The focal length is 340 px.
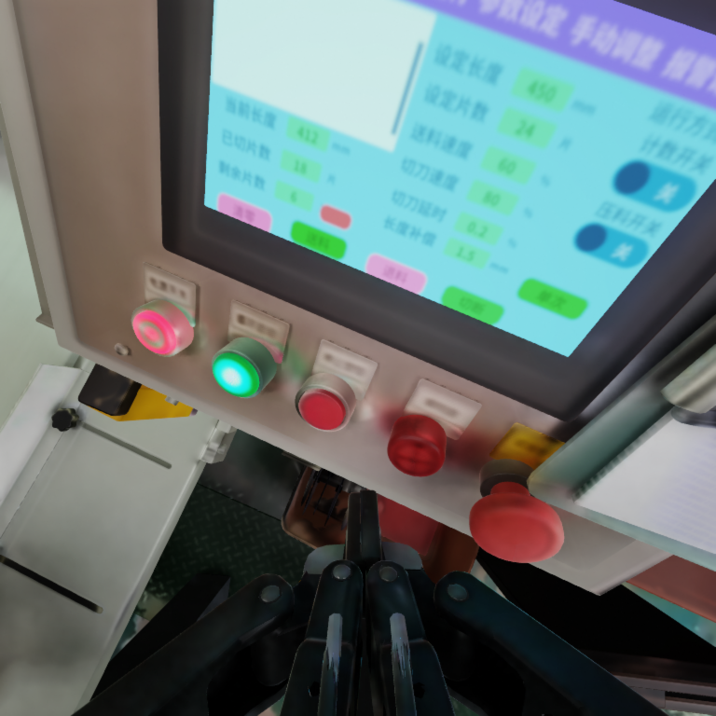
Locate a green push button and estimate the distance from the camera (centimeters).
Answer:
(237, 377), 17.0 centimeters

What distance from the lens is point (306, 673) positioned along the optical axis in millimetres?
65

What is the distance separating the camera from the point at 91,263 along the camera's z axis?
0.185 m

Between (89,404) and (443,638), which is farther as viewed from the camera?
(89,404)

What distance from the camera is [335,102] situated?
10.9 centimetres

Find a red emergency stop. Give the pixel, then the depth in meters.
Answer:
[515, 530], 0.143 meters

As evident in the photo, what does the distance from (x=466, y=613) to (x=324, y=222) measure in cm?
12.9

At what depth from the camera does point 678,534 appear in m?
0.147

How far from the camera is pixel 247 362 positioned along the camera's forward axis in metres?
0.165

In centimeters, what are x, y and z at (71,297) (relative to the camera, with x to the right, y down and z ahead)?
(-17.2, -3.6, 20.2)

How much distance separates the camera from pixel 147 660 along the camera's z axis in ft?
0.235

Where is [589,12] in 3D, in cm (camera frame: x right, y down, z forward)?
(5.8, -8.7, 8.5)

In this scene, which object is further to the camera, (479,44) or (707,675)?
(707,675)

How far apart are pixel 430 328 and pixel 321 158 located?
2.99 inches

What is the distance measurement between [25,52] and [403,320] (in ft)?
0.626

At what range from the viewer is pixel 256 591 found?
3.45 inches

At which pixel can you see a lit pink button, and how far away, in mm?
(163,337), 177 mm

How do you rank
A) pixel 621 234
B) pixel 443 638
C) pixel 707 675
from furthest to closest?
1. pixel 707 675
2. pixel 621 234
3. pixel 443 638

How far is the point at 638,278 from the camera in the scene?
113mm

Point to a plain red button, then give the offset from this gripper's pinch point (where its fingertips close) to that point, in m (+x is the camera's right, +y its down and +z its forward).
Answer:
[333,410], offset (-0.014, -0.037, 0.028)

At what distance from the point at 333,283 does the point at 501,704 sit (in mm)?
139
